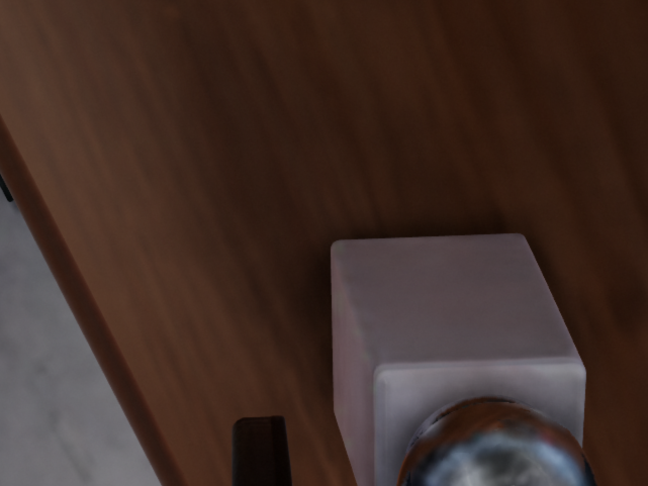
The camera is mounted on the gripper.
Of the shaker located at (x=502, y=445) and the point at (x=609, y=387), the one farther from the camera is the point at (x=609, y=387).
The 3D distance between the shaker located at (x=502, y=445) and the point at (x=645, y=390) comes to 9.2cm.
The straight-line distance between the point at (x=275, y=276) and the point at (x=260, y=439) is 6.6cm.
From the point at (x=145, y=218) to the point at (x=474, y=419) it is 8.7cm.
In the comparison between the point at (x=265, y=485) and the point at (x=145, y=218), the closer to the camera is the point at (x=265, y=485).
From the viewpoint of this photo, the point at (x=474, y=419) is 14.6cm away.
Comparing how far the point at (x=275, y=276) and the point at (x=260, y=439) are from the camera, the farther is the point at (x=275, y=276).
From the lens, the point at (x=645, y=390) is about 22.6cm away.
